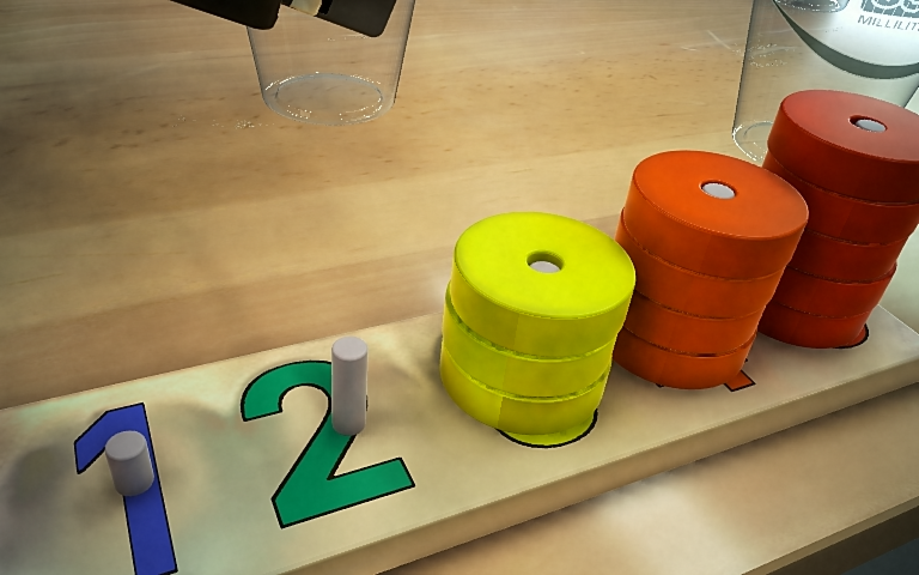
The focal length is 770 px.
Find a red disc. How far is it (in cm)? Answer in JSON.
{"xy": [866, 165], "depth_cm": 16.2}
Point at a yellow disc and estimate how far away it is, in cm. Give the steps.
Location: (573, 312)
Endpoints: (452, 269), (630, 299)
Span in pixels = √((630 − 452)² + (299 − 269)²) = 181 px
Actual span ≈ 3.5 cm
Depth = focal length × actual span / span in pixels = 770 × 3.5 / 181 = 14.9 cm
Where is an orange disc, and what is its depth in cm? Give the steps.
Location: (657, 222)
Endpoints: (628, 192), (800, 237)
Span in pixels = √((800 − 628)² + (237 − 192)²) = 178 px
Actual span ≈ 3.5 cm
Depth = focal length × actual span / span in pixels = 770 × 3.5 / 178 = 15.1 cm
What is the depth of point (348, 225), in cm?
23.6
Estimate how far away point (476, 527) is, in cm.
14.8
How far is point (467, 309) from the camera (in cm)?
15.0
